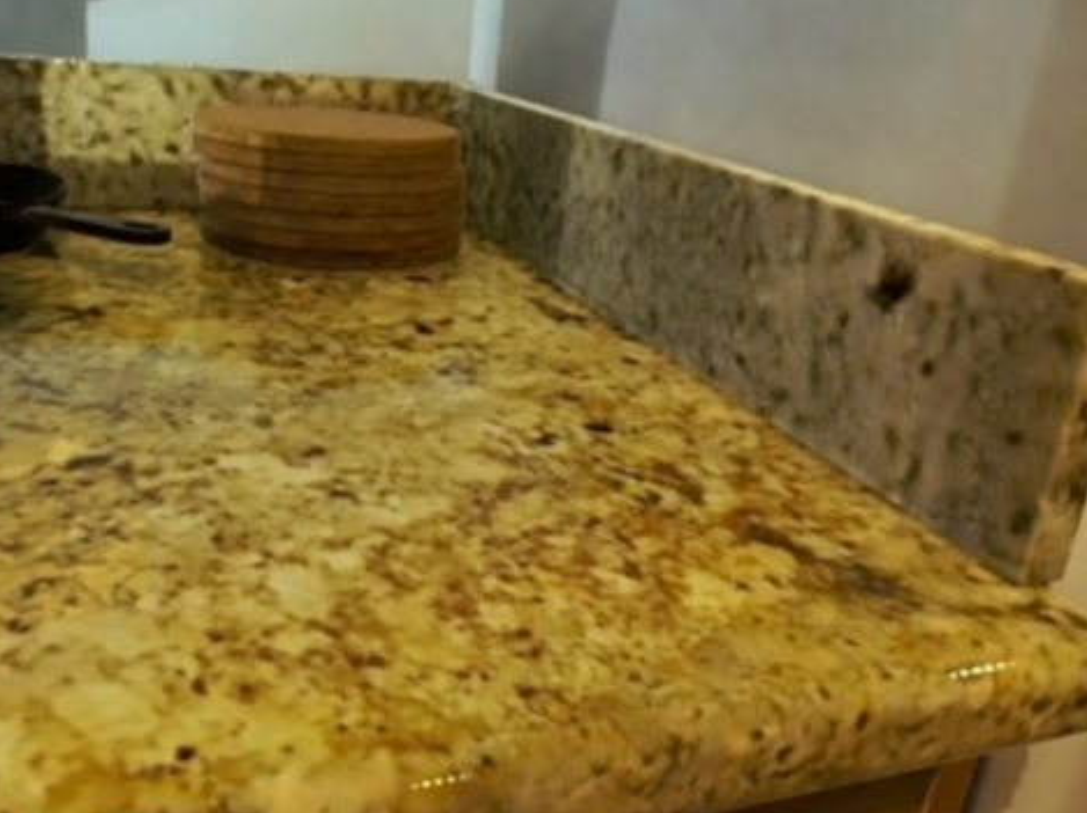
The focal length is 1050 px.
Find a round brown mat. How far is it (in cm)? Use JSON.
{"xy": [365, 186], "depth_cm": 63.4}
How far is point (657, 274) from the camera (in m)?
0.54
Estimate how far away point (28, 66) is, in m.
0.71
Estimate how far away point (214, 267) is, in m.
0.63
